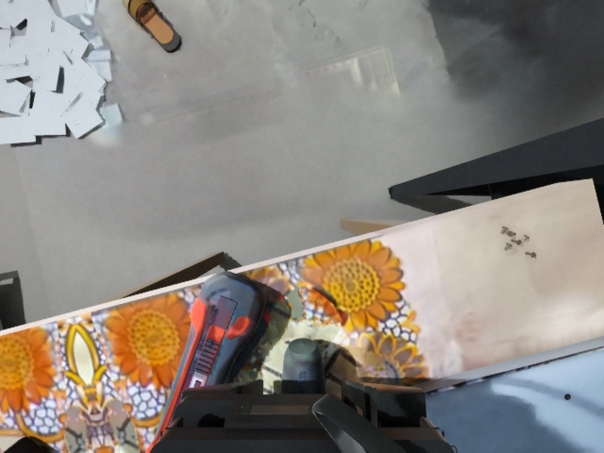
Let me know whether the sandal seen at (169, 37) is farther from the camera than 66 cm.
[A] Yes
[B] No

A

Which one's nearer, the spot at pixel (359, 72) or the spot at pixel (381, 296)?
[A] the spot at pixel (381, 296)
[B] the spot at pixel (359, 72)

A

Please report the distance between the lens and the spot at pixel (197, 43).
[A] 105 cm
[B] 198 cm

A

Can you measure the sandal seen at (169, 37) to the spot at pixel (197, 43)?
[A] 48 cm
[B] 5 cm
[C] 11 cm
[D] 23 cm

C

